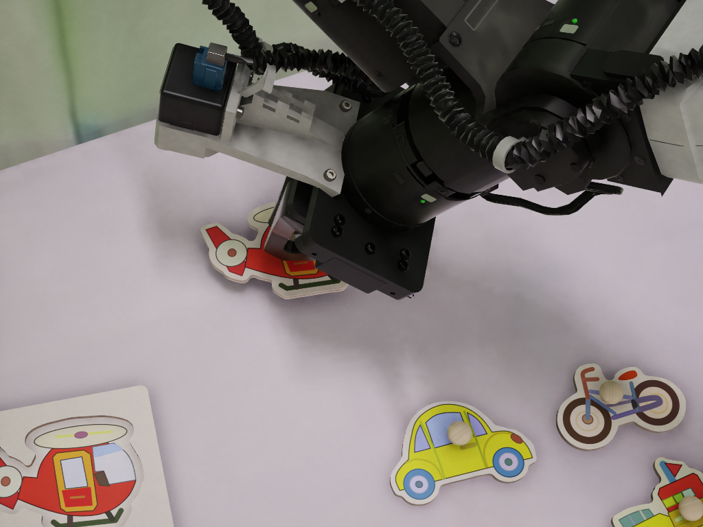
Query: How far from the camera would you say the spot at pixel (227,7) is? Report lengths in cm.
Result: 55.7
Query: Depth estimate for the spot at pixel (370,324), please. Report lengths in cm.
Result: 71.6
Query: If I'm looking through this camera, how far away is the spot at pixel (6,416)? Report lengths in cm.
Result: 67.4
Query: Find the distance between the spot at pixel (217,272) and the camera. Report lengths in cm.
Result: 72.2
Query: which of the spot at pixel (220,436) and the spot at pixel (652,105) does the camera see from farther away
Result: spot at pixel (220,436)
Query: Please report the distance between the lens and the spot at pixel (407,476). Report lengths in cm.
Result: 67.8
